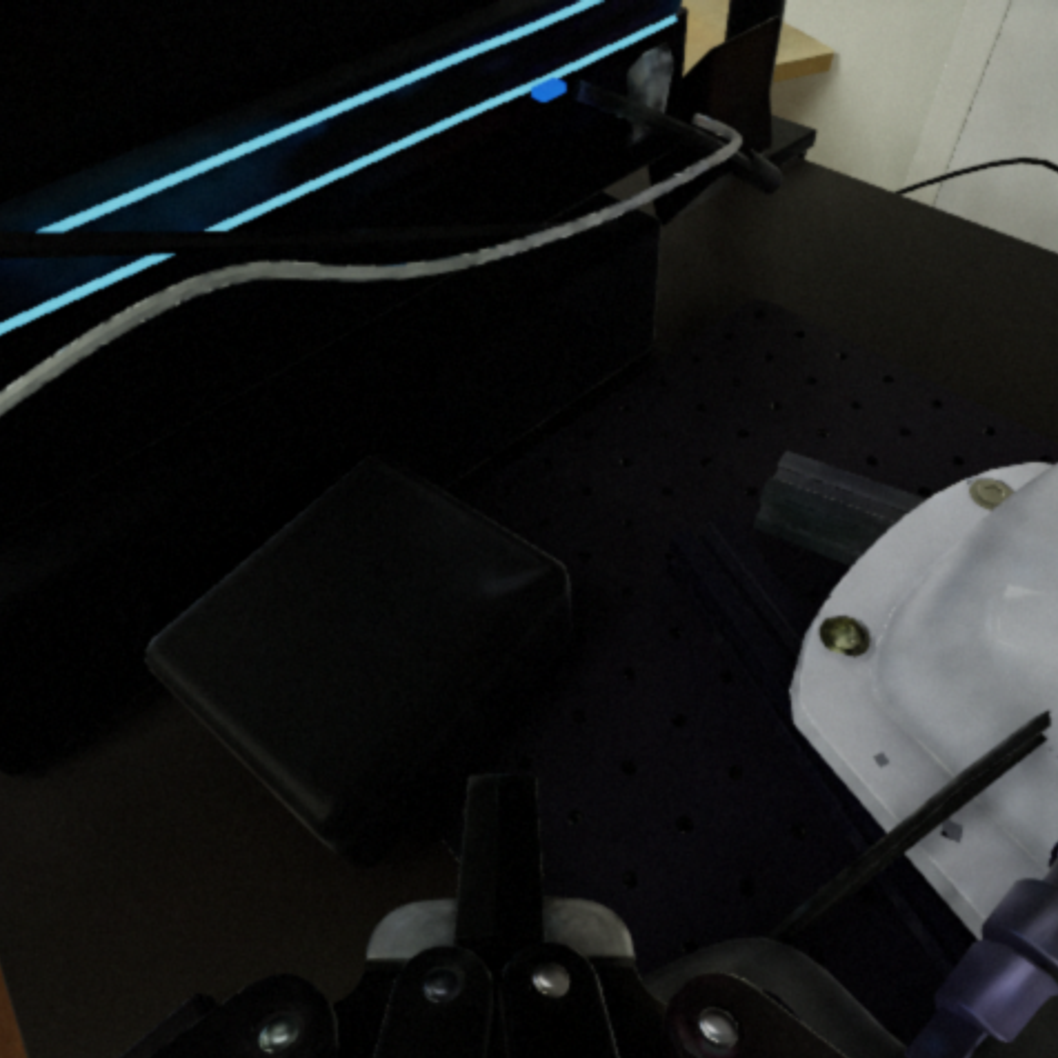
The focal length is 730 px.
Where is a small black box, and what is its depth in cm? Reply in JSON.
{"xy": [278, 663], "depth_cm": 23.5}
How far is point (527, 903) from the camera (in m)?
0.10
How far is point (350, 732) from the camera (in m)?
0.22
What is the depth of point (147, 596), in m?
0.28
